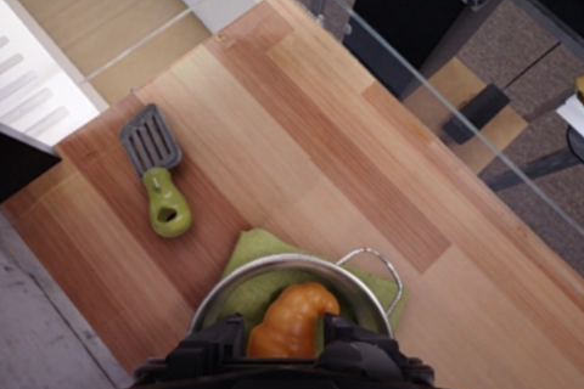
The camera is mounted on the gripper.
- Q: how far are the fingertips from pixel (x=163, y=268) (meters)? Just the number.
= 0.085
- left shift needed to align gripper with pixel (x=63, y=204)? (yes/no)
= yes
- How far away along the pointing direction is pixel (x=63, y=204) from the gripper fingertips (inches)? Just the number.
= 0.8
